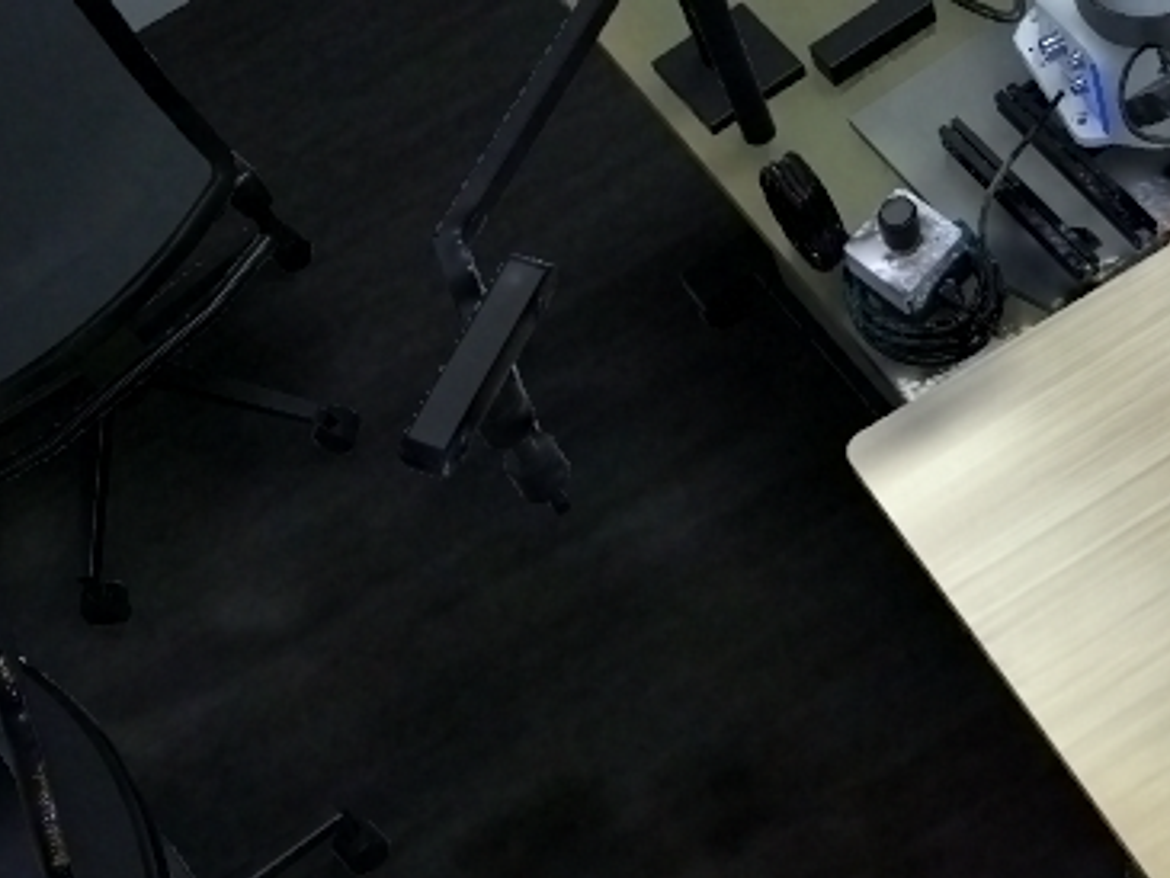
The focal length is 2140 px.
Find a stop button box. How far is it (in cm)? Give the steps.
Pixel: (931, 273)
Edge pixels: (865, 223), (964, 301)
Size in the image = √((964 - 865)² + (301 - 223)²) = 126 px
Actual size ≈ 10.7 cm
Depth = focal length × actual size / size in the image = 2140 × 10.7 / 126 = 181.7 cm
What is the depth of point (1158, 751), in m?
1.475
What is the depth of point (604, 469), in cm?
288.2
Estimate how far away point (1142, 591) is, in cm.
153.7
